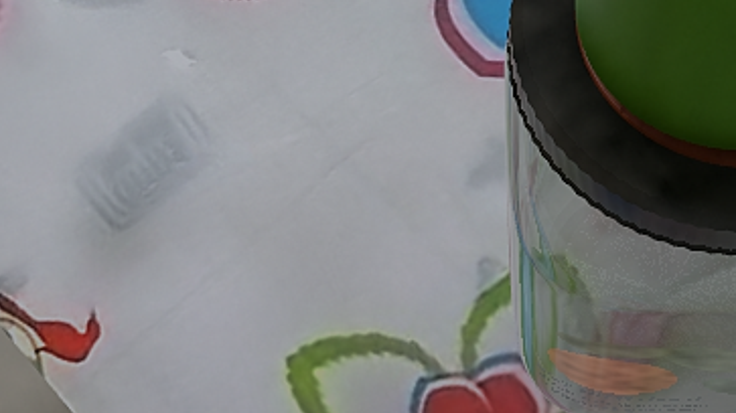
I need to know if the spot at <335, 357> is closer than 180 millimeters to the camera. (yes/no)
No

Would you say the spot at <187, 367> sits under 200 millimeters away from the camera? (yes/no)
No

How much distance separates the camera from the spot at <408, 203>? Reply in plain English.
Roughly 377 millimeters.

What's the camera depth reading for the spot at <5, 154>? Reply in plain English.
I'd say 395 millimeters.

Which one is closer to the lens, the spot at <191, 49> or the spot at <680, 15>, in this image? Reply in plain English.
The spot at <680, 15> is in front.

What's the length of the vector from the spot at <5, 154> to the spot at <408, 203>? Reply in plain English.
111 millimeters or so.

